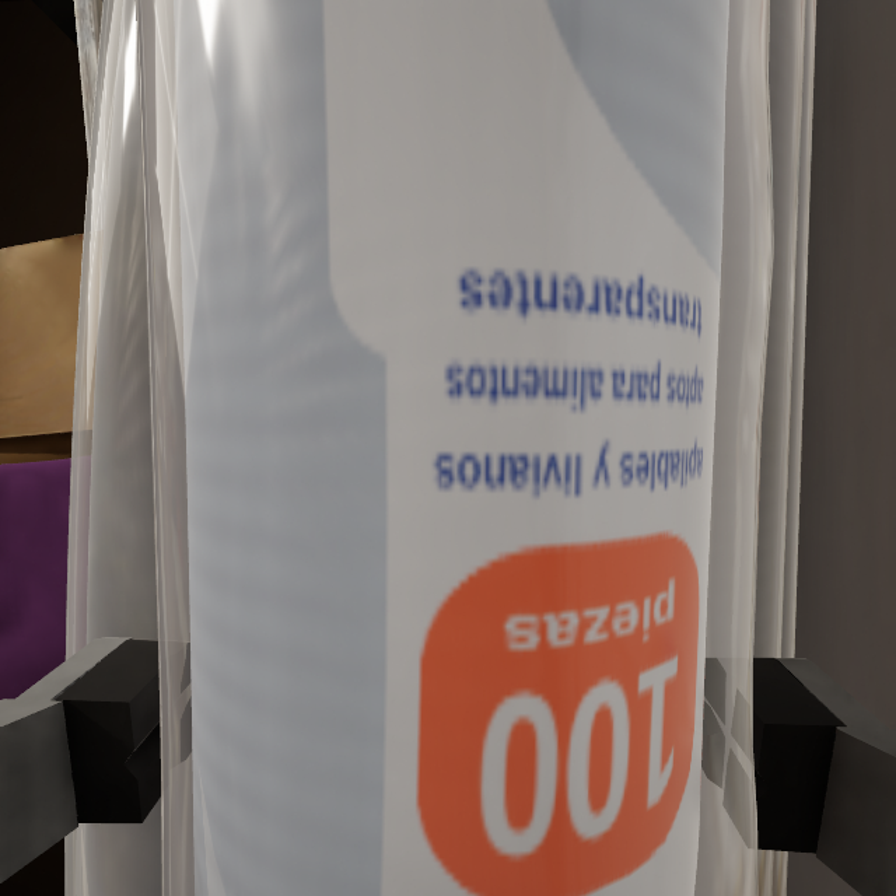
Estimate how much forward motion is left before the fingertips come level with the surface at (45, 606). Measure in centimeters. -> ~19.4 cm.
Determine the left-right offset of the surface at (49, 627) from the fingertips. Measure in centimeters. -> Left by 23.2 cm.
Ignoring left-right and up-down, how far ahead of the fingers along the approach axis is the surface at (49, 627) in centimeters? -> ~19.2 cm.
Distance of the surface at (6, 434) from the gripper fingertips in centimeters? -> ~34.0 cm.
What left-right shift would put the TCP in line with the surface at (45, 606) in centimeters? -> Left by 23.5 cm.
